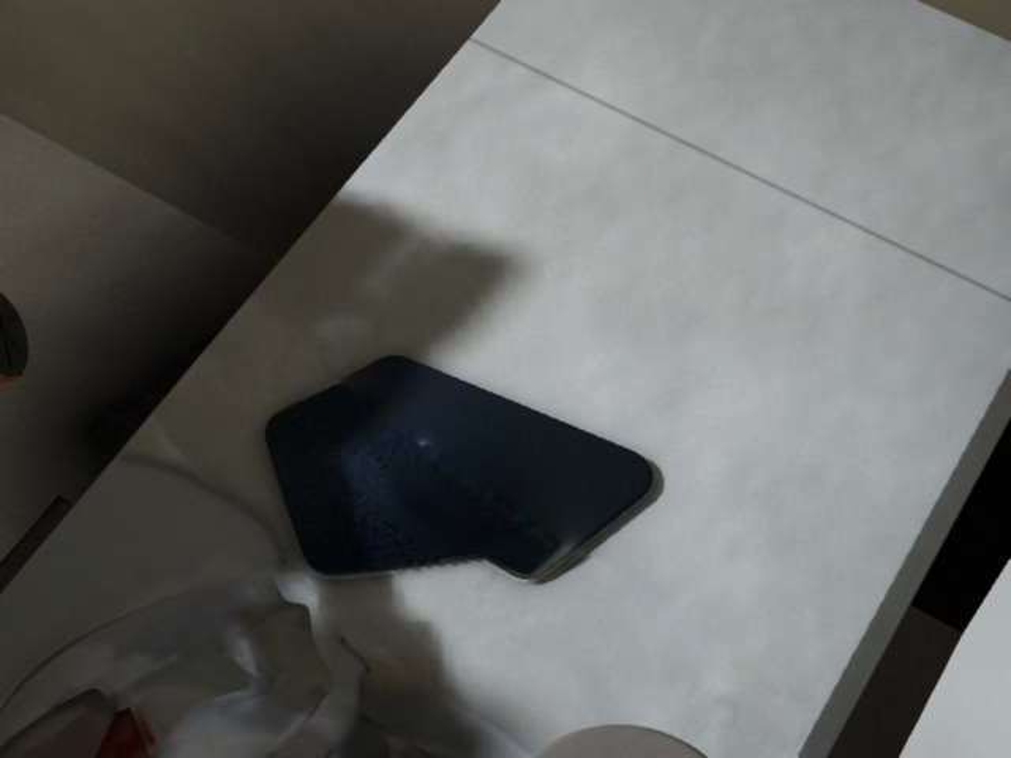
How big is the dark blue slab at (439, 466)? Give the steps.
Physical size ≈ 28.2 cm
Endpoints: (273, 464), (652, 470)
Size in pixels = √((652 − 273)² + (470 − 464)²) = 379 px
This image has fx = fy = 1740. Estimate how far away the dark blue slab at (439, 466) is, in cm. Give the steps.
Distance = focal length × physical size ÷ size in pixels = 1740 × 28.2 ÷ 379 = 129.5 cm
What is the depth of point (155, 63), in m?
2.41
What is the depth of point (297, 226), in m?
2.54
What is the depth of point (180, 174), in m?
2.62
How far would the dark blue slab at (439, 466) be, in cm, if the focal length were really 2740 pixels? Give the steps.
Distance = focal length × physical size ÷ size in pixels = 2740 × 28.2 ÷ 379 = 203.9 cm
